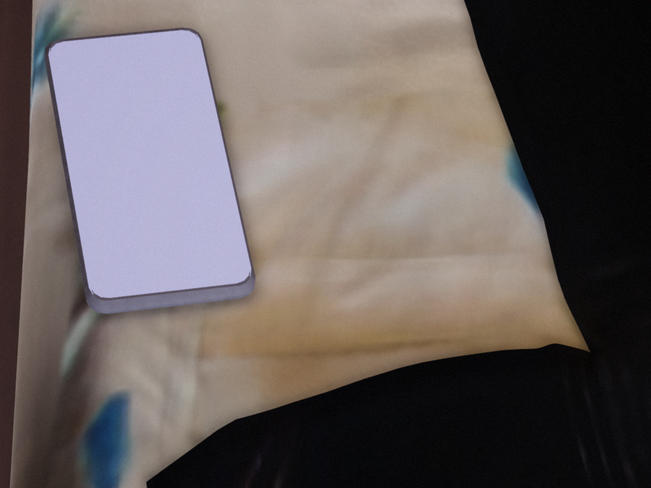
Question: What's the depth to the surface at x=324, y=464? Round it. Tell me briefly.
Answer: Roughly 1.01 metres.

Question: What distance separates the surface at x=596, y=394 from the camera? Round it. Tell me briefly.
Answer: 1.04 metres.

Question: I want to know how far the surface at x=614, y=323 is from the camera. Round it. Tell me briefly.
Answer: Estimated at 1.07 metres.

Question: Estimate the real-world distance between the surface at x=614, y=323 and the surface at x=108, y=228. Round it. Tell me briefly.
Answer: Roughly 0.22 metres.

Question: Compute the depth of the surface at x=644, y=70 in camera coordinates. Round it. Tell me briefly.
Answer: 1.15 metres from the camera.

Question: Where along the depth axis is the surface at x=108, y=228, counting from the camera? Round it. Answer in a sentence.
Answer: Its depth is about 1.08 metres.

